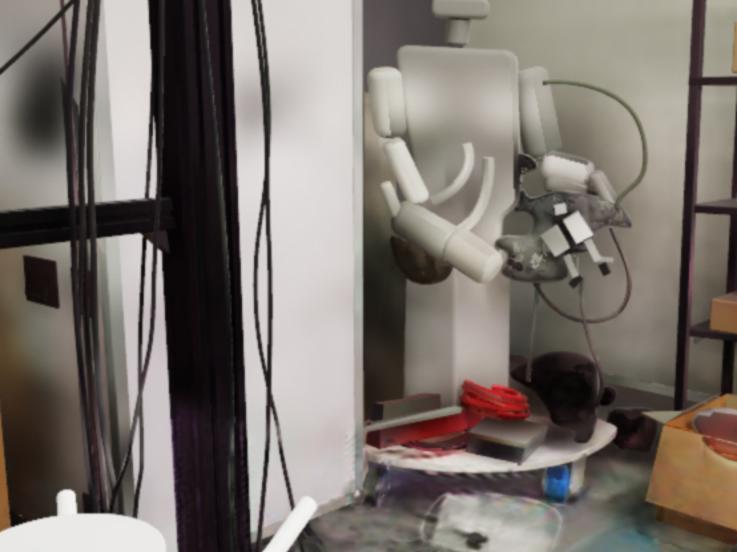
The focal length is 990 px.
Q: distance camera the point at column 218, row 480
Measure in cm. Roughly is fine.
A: 140
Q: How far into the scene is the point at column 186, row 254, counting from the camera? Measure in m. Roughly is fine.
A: 1.35
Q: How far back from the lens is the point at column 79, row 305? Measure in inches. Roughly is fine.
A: 47
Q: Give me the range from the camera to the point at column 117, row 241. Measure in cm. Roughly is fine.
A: 198
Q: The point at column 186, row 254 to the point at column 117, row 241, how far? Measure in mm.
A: 687
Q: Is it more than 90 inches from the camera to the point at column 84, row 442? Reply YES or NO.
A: NO
